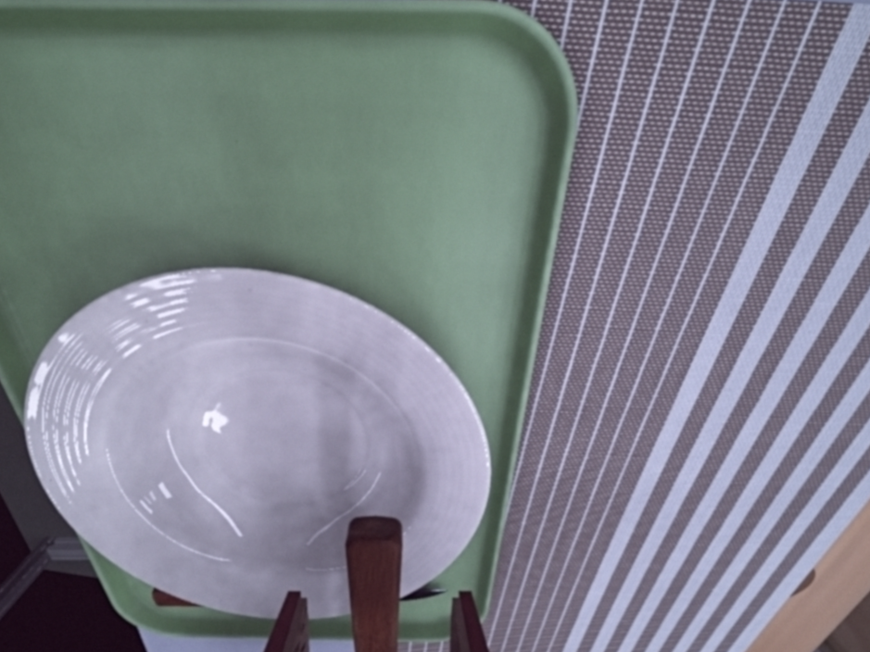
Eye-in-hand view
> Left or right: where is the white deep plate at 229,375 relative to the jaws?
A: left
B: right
A
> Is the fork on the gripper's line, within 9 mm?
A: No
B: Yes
A
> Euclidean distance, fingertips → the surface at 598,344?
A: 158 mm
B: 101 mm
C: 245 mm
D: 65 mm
A
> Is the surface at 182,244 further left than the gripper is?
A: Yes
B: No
A
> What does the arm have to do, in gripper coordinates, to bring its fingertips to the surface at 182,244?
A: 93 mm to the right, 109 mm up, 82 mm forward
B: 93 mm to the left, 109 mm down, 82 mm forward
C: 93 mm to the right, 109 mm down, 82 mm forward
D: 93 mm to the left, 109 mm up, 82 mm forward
D
